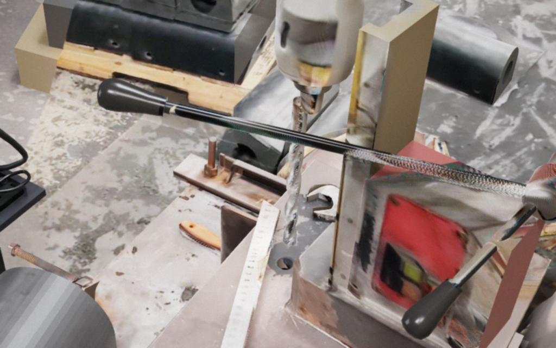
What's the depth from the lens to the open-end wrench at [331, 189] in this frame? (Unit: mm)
Approximately 1159 mm.
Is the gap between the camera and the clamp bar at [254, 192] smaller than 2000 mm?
yes
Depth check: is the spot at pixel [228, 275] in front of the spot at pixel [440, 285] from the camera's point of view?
no
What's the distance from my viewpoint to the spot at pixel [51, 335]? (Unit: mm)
That's 1023 mm.
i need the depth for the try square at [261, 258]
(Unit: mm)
The depth is 1050 mm.
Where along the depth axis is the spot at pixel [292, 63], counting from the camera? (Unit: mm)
838 mm.
